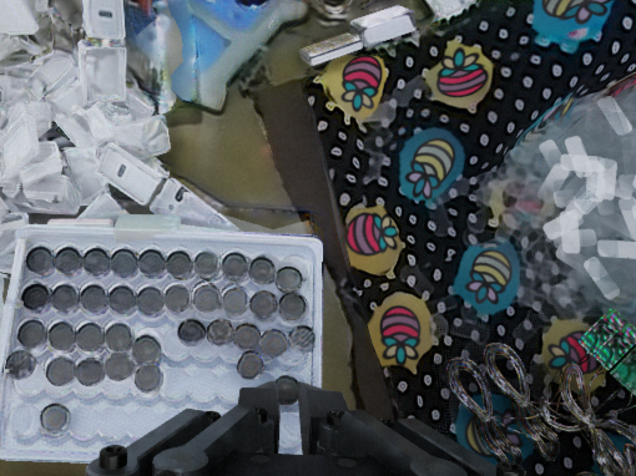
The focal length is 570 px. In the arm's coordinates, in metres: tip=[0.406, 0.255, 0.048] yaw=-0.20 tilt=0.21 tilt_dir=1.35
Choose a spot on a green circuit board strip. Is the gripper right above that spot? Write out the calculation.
Green circuit board strip: pixel (634, 368)
Going straight down, the gripper lands at: (285, 387)
Gap right in the picture ~ 0.153 m
Gap up in the picture ~ 0.014 m
Picture right, in the arm's axes = (cos(yaw), sin(yaw)) = (cos(-0.20), sin(-0.20)) = (0.980, -0.199)
Picture up, in the arm's axes = (-sin(yaw), cos(yaw)) = (0.199, 0.980)
Move = gap right * picture right + gap up * picture up = 0.153 * (0.980, -0.199) + 0.014 * (0.199, 0.980) = (0.153, -0.017) m
New position = tip + move = (0.406, 0.255) + (0.153, -0.017) = (0.559, 0.238) m
Length of the move = sqrt(0.153**2 + (-0.017)**2) = 0.154 m
Lined up (within 0.02 m)? 0.154 >= 0.02, so no
